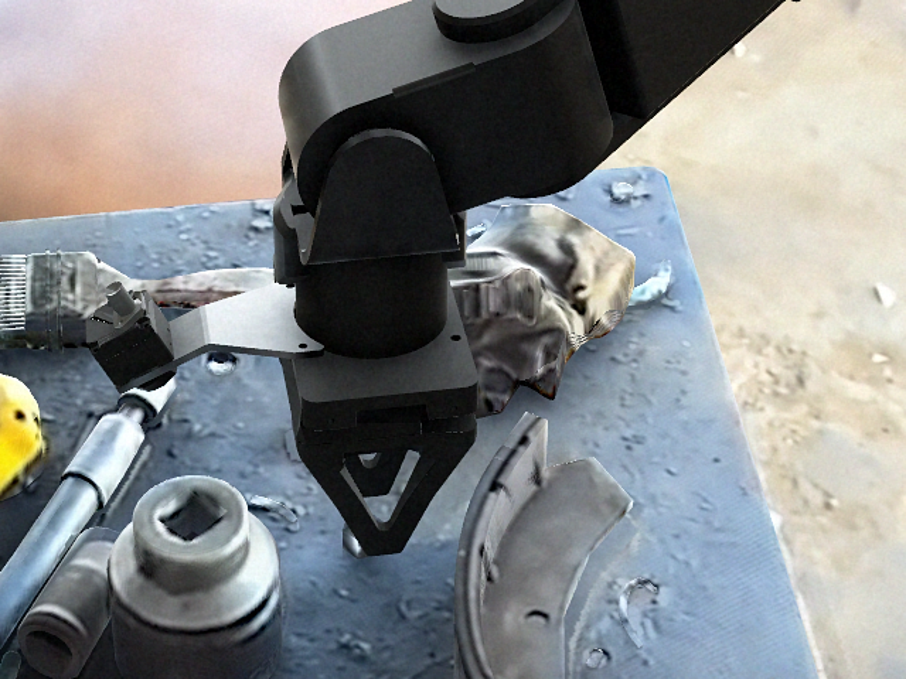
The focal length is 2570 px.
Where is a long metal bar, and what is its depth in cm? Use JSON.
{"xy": [91, 490], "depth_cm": 103.7}
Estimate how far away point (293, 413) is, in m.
0.960
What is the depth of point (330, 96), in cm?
89.2
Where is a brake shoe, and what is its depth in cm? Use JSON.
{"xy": [569, 511], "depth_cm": 99.9}
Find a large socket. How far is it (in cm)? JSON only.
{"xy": [213, 563], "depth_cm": 94.0}
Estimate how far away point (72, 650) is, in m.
0.969
